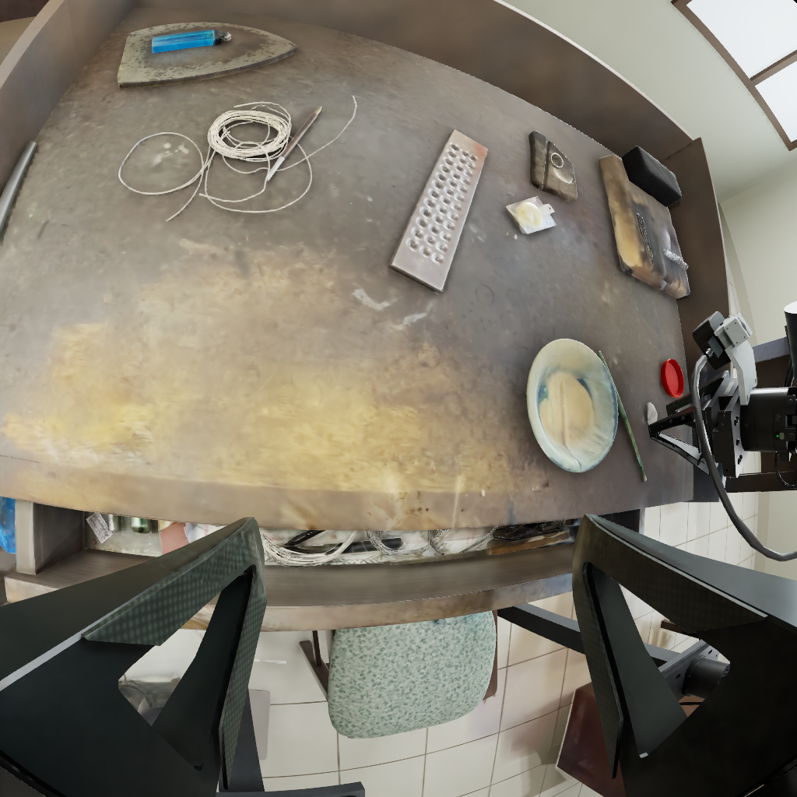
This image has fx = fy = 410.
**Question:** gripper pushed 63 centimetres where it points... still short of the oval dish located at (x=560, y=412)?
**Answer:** no

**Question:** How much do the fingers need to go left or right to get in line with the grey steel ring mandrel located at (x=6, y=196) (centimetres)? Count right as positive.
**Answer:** -31.7

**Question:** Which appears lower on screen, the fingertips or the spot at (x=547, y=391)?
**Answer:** the fingertips

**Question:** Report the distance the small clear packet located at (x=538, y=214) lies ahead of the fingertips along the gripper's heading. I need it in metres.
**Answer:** 0.357

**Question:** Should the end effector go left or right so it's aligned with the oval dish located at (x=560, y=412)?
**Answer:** right

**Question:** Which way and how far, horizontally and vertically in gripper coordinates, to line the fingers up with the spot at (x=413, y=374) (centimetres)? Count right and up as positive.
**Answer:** (0.7, -2.7)

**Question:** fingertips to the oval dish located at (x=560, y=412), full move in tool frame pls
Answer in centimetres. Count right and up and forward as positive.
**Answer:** (14.5, -7.3, 25.8)

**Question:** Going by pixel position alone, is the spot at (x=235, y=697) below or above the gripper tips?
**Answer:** below

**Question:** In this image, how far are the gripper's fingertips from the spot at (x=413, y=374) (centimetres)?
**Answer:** 22.8

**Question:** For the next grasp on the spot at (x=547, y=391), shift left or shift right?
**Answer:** right

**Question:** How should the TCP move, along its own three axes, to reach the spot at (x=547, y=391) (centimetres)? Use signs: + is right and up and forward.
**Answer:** (13.1, -5.3, 26.3)

